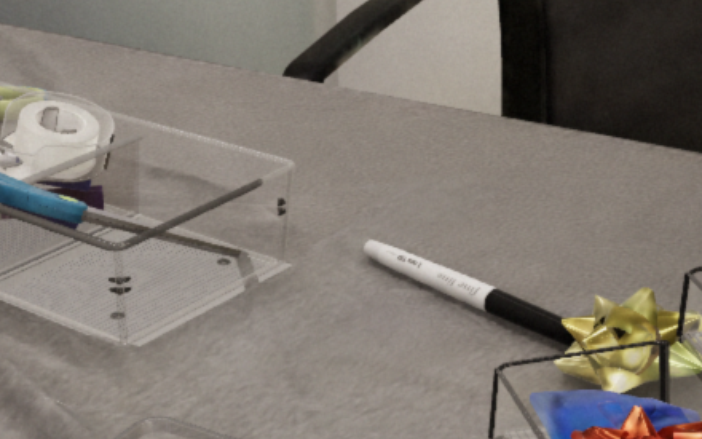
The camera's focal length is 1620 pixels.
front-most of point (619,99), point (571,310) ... point (571,310)
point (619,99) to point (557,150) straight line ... 31 inches
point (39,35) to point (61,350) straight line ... 20 inches
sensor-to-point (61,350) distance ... 29 inches
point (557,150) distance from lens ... 38 inches
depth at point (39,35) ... 48 inches
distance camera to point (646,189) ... 36 inches
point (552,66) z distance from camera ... 68 inches
